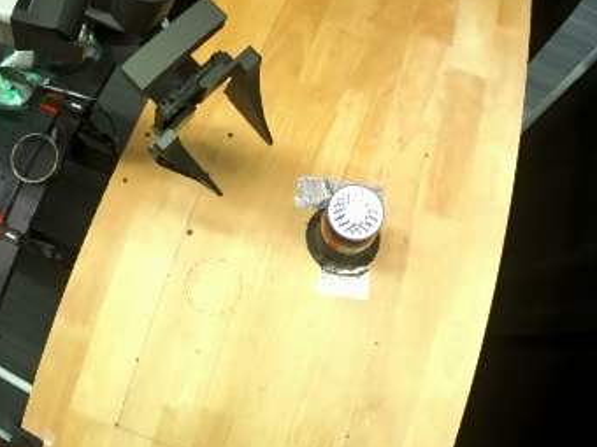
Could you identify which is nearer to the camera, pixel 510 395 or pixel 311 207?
pixel 311 207

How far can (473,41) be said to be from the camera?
756 millimetres

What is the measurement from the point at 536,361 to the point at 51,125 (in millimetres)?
1105

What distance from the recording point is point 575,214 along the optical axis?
0.931 meters

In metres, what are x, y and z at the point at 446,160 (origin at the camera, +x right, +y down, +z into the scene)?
(0.228, -0.095, 0.699)

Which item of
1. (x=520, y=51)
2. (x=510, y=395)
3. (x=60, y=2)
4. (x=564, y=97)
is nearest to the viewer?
(x=60, y=2)

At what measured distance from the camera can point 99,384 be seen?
609 mm

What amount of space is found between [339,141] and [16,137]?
54.3 centimetres

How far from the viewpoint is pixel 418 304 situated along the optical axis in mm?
645

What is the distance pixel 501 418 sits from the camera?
98.0cm

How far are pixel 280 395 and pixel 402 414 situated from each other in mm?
169

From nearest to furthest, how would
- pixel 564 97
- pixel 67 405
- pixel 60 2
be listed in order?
pixel 60 2, pixel 67 405, pixel 564 97

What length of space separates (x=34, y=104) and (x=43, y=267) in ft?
3.180

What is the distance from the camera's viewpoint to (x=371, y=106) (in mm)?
719

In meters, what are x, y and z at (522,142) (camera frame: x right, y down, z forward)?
(0.712, -0.246, 1.377)

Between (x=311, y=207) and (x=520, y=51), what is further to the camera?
(x=520, y=51)

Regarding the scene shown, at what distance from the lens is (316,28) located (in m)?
0.754

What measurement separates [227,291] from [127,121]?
1.217 m

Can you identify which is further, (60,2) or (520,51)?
(520,51)

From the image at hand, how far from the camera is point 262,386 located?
0.616 metres

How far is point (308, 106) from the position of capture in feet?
2.353

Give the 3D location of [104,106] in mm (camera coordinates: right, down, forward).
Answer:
(-739, -429, 1654)

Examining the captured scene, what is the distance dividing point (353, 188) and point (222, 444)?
385 millimetres
